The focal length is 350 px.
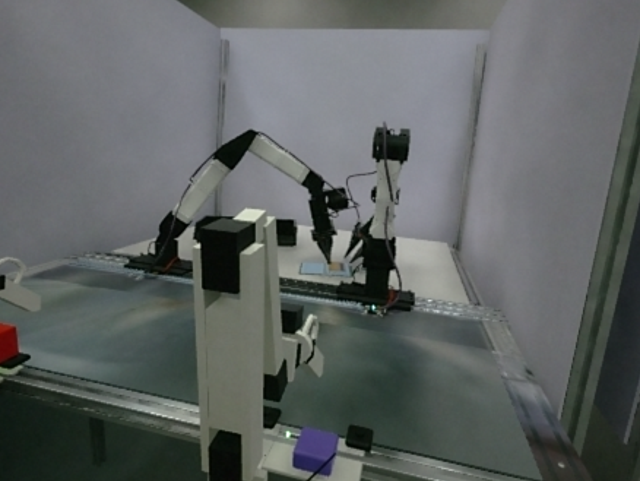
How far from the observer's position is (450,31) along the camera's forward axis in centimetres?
137.5

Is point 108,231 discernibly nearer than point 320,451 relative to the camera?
No

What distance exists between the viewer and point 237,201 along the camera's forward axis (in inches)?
71.77

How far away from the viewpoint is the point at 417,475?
41.3cm

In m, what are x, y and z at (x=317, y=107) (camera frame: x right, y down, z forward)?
(-0.004, -0.639, 1.601)

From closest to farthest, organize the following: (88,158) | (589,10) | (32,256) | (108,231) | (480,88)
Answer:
(589,10) < (32,256) < (88,158) < (108,231) < (480,88)

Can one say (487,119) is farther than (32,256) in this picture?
Yes

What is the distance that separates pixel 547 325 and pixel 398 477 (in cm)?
38.5

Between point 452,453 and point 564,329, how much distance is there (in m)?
0.276

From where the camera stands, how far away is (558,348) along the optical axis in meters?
0.551

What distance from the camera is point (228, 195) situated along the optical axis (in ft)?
6.000

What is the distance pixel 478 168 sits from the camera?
1.317 metres

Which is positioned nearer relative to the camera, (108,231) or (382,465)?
(382,465)

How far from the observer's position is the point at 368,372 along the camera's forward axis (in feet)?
1.949

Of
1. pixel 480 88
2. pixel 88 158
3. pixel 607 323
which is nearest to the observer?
pixel 607 323

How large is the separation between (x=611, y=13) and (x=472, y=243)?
92.4 centimetres

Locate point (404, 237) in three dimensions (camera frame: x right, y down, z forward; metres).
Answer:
(0.410, -0.023, 1.631)

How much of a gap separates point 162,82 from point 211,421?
1.414 meters

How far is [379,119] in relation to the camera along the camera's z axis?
153.7cm

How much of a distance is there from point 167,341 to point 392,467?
44.3 centimetres

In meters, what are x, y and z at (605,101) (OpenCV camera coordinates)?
(0.418, -0.204, 0.460)

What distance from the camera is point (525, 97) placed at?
81.9 centimetres

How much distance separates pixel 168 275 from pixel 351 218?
92.8 centimetres
